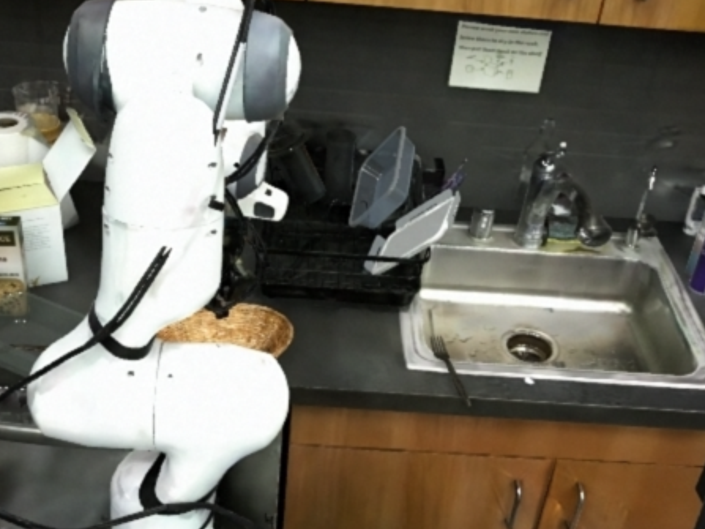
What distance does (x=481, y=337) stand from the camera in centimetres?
189.6

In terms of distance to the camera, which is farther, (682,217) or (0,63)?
(682,217)

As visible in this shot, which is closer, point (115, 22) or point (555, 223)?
point (115, 22)

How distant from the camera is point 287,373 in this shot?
1.54m

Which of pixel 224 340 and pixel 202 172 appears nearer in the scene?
pixel 202 172

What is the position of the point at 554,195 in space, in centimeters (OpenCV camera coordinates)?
(37.9, -13.0, 183.4)

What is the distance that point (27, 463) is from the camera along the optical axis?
160.0cm

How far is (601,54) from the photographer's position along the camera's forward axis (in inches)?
73.86

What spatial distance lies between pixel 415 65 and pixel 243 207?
2.087 ft

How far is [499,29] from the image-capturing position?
1.84 meters

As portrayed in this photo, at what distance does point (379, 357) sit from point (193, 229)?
78.9 cm

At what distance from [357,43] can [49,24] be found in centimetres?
57.6

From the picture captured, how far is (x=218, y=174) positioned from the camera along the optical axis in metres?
0.86

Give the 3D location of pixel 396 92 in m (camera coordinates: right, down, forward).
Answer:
(0.086, -0.335, 1.910)

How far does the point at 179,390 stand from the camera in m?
0.91

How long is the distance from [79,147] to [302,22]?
484mm

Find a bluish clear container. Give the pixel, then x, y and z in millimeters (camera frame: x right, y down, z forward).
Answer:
(380,168), at (57, -192, 1951)

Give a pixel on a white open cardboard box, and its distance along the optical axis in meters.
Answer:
(0,199), 1.614 meters

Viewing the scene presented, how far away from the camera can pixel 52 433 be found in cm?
92.2

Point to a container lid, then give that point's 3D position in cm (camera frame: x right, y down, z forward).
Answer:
(432, 231), at (13.5, -5.6, 164.1)
